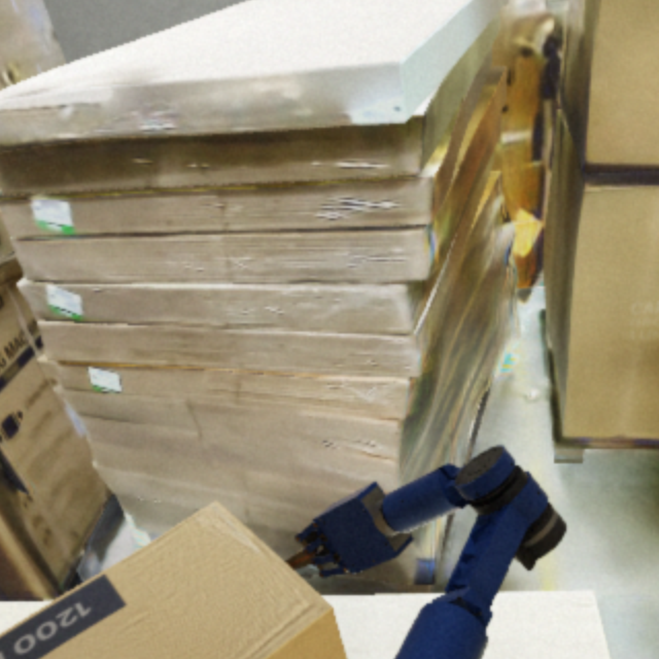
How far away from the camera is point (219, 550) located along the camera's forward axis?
2.650 ft

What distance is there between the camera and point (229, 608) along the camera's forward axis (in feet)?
2.39

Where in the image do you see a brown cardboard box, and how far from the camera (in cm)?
[178,657], 67.9 cm

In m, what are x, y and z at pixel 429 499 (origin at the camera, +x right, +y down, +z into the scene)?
(0.102, 0.175, 0.664)

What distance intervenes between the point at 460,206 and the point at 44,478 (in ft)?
4.50

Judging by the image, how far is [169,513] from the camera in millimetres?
1974

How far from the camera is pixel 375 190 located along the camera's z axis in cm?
125.2

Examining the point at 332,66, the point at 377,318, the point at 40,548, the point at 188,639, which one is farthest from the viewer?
the point at 40,548

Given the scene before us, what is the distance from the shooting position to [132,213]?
1.41m

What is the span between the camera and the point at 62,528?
196.1 cm

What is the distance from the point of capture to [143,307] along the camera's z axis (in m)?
1.51

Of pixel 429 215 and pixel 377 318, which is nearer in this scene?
pixel 429 215

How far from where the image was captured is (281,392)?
5.025 ft

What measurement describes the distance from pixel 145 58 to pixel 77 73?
0.463 ft

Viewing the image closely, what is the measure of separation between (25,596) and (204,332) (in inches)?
41.66

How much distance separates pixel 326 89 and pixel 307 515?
102.5 centimetres

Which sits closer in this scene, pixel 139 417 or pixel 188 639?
pixel 188 639

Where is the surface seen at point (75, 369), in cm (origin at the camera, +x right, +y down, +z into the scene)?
(-64.5, 11.0, 171.8)
